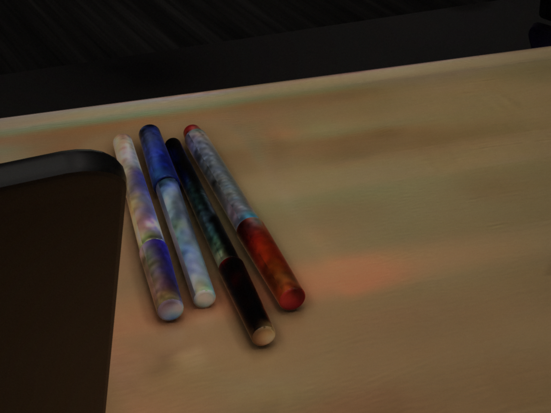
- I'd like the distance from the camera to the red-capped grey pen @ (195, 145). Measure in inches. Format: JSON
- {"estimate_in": 19.8}
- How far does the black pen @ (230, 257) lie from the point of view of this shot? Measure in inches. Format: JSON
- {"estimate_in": 16.6}
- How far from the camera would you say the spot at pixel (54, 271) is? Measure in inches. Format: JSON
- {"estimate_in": 6.5}
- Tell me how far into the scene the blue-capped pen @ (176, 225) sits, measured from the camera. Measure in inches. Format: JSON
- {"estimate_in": 17.5}
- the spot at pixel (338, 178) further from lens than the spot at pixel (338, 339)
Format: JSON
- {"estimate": true}
